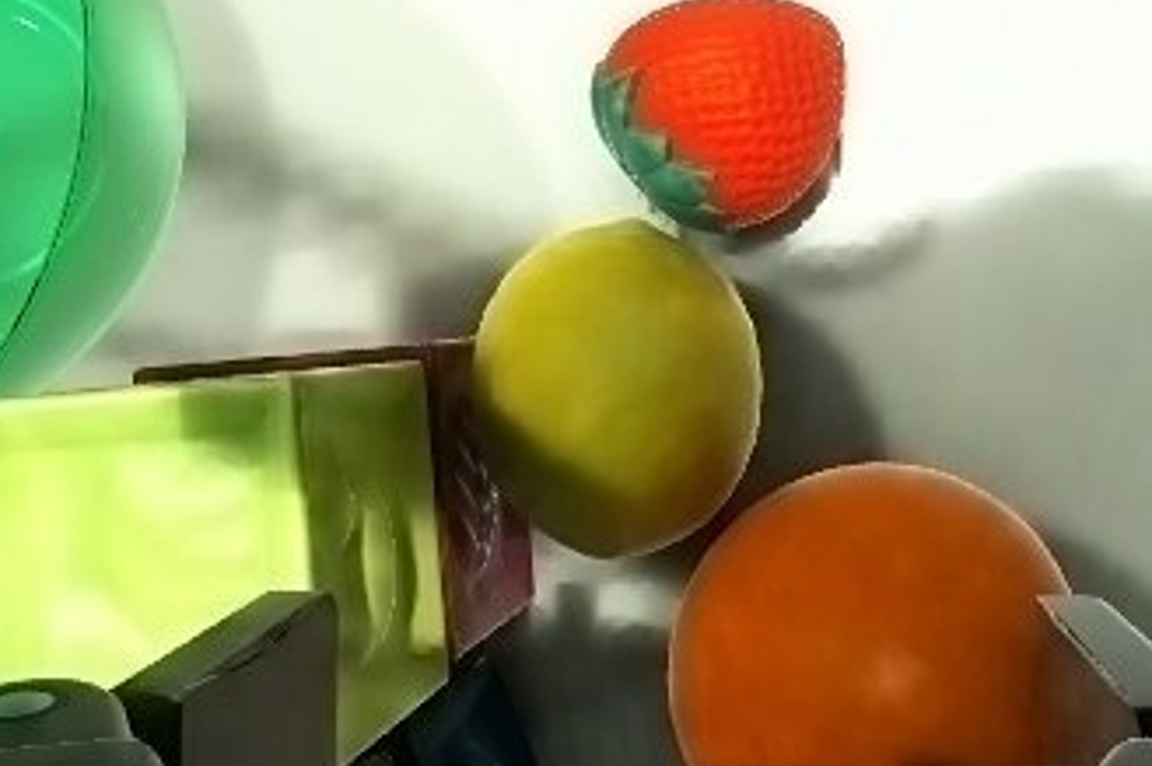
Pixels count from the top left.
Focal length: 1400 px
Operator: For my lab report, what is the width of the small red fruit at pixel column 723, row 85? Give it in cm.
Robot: Looks like 4.6 cm.
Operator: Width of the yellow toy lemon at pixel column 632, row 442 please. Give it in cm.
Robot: About 5.2 cm across.
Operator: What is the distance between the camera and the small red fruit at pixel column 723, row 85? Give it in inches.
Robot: Depth: 9.6 in.
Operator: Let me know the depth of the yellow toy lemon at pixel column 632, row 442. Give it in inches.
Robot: Looks like 9.1 in.
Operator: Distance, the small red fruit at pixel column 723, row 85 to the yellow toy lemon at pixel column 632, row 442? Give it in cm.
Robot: Close to 6.3 cm.
